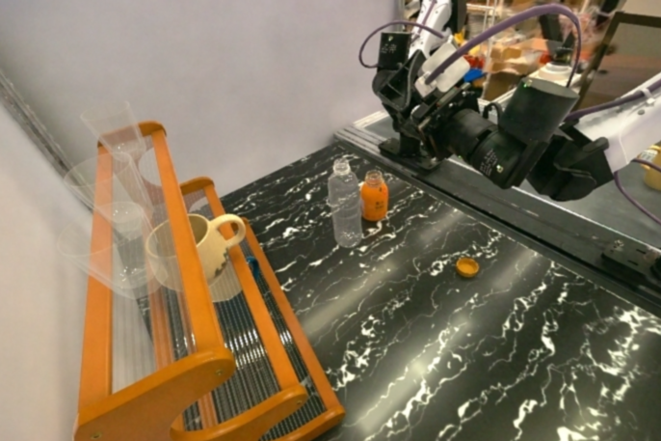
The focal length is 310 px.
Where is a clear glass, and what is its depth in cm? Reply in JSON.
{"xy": [118, 248], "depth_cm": 24.2}
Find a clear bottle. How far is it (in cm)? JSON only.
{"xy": [346, 196], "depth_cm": 60.3}
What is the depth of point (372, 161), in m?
0.98
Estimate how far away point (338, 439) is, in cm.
44.6
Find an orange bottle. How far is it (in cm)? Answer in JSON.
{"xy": [373, 196], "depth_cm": 71.0}
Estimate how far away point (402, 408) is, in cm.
46.6
